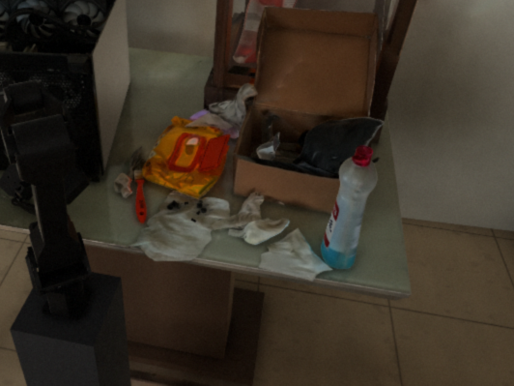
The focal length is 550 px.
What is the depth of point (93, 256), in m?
1.538
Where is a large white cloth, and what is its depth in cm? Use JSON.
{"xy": [189, 242], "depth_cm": 101.3}
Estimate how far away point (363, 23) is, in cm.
116.5
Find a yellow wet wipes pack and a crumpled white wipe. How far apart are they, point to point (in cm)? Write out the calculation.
Yellow wet wipes pack: pixel (190, 156), depth ≈ 117.7 cm
Crumpled white wipe: pixel (263, 233), depth ≈ 101.1 cm
Difference in the image plane ≈ 19.5 cm
Depth difference = 117.7 − 101.1 = 16.6 cm
Total distance = √(difference in the image plane² + depth difference²) = √(19.5² + 16.6²) = 25.6 cm
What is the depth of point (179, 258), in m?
0.983
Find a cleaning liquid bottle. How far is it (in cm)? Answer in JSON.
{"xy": [359, 182], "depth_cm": 85.4}
